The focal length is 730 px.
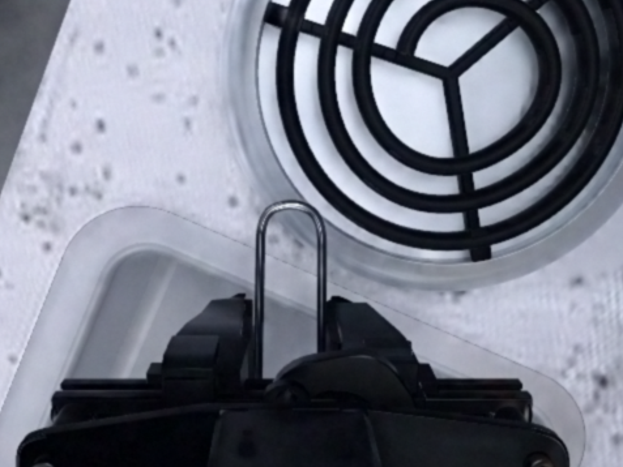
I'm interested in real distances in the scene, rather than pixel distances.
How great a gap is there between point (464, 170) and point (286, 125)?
0.174ft

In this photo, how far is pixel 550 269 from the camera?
0.239 m

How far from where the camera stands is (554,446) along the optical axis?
0.451 feet

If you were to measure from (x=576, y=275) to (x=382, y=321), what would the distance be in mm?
95

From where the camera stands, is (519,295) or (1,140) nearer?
(519,295)

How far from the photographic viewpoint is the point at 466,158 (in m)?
0.213

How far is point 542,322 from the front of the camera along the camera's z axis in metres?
0.243

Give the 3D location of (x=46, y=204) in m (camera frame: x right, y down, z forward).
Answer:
(-0.084, -0.009, 0.228)

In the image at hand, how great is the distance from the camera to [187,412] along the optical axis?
0.133 m

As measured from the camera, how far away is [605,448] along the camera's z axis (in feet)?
0.832

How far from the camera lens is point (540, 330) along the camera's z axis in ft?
0.800

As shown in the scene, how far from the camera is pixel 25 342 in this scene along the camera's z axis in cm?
23.8

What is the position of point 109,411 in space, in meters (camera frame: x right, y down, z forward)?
(-0.042, 0.037, 0.151)

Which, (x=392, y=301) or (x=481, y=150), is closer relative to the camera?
(x=481, y=150)

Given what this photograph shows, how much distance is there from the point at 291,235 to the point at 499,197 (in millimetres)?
65

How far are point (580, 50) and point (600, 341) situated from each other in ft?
0.318

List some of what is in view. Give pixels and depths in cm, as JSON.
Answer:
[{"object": "silver metal pan", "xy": [307, 210], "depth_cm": 18.1}]

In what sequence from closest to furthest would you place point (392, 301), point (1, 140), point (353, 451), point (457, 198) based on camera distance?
point (353, 451) < point (457, 198) < point (392, 301) < point (1, 140)
